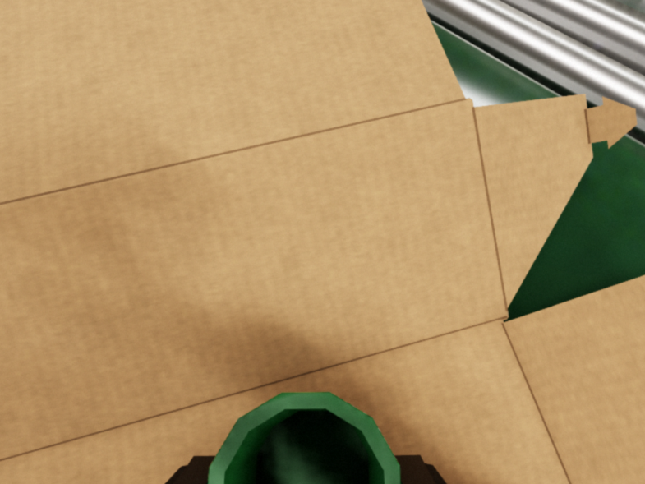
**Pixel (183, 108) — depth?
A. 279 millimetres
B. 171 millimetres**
B. 171 millimetres

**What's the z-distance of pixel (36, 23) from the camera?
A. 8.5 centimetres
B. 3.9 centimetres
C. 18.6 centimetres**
C. 18.6 centimetres

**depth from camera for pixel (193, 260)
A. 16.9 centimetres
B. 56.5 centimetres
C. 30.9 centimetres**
A. 16.9 centimetres

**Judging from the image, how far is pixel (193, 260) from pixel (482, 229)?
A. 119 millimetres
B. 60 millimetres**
A. 119 millimetres

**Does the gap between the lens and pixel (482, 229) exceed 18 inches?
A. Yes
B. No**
B. No

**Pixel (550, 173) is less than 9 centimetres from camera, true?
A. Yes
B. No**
B. No

